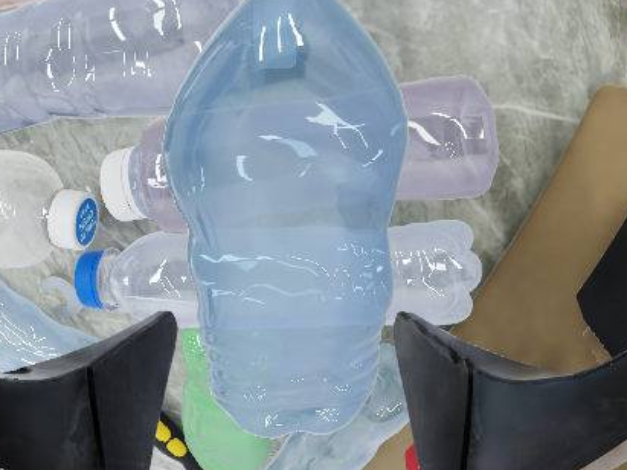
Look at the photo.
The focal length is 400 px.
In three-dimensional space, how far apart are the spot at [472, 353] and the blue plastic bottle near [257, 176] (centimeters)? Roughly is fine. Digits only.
8

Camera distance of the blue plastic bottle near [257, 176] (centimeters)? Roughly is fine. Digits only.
11

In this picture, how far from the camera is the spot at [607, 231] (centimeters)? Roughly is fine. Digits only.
14

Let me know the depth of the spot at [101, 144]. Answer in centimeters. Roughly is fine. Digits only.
19

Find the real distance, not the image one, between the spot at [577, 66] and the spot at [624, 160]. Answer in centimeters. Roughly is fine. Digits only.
7

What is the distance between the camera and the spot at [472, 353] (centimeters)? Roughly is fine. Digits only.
10

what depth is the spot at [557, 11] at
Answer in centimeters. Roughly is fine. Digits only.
16

